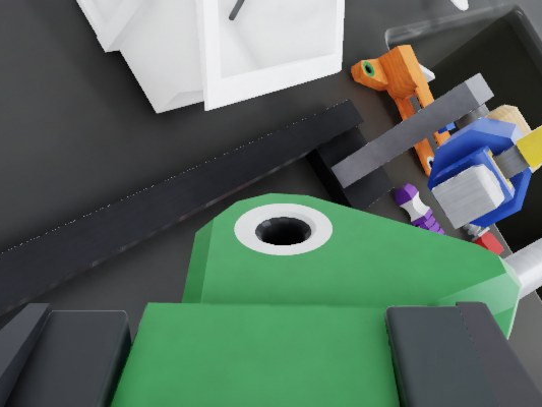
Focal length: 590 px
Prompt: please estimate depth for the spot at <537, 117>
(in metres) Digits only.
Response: 1.070

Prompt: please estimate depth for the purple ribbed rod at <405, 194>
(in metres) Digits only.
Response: 0.538

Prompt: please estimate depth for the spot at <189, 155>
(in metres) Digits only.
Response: 0.414

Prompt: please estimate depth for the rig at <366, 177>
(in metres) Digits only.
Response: 0.507

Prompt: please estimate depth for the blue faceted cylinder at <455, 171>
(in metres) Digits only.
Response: 0.315

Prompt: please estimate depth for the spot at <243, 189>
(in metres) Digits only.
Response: 0.432

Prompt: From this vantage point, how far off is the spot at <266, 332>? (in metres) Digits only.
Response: 0.077

